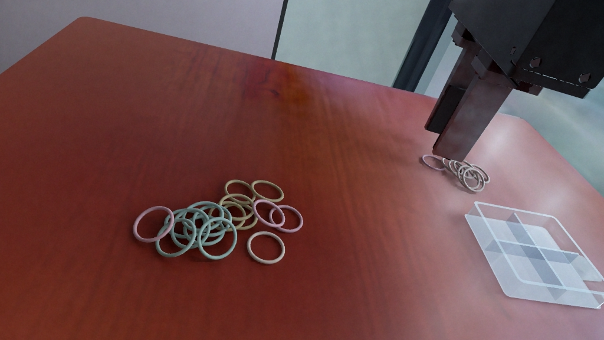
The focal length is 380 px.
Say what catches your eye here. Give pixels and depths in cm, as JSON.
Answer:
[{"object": "pink hair tie", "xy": [253, 206], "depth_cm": 20.5}, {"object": "pale yellow ring", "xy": [262, 181], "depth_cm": 23.4}, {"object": "clear plastic case", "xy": [537, 250], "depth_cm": 24.0}, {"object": "light blue hair tie", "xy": [234, 229], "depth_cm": 18.9}]

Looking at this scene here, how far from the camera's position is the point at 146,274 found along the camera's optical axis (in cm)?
16.8

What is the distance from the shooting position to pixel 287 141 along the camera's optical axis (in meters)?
0.283

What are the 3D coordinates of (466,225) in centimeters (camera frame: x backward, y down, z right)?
(-25.9, 3.8, 11.2)

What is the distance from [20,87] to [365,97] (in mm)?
284

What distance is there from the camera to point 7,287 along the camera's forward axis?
0.148 m

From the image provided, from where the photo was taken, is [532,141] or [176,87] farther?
[532,141]

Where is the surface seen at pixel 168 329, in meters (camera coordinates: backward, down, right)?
(-0.152, 0.064, -0.053)

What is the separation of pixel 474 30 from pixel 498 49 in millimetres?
45

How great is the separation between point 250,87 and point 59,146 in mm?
163

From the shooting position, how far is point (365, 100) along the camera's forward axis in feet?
1.241

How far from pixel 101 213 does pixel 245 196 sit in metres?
0.073

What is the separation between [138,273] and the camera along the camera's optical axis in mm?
168

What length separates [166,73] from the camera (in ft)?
1.034

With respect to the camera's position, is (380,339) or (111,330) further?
(380,339)

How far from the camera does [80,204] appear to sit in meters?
0.189

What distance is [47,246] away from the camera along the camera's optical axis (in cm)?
16.6
